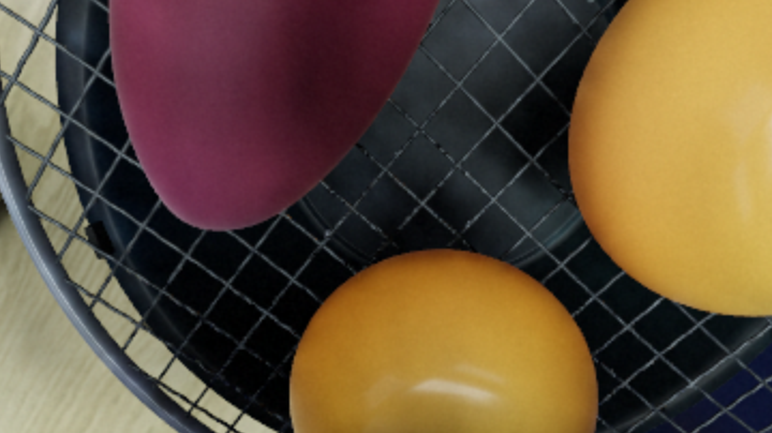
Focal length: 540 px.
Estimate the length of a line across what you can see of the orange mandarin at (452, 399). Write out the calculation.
Real span ≈ 7.0 cm
Edge pixels: (289, 399), (597, 399)
Apparent span = 597 - 289 = 308 px
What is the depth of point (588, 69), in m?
0.107
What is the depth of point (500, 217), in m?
0.254
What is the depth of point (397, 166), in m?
0.245
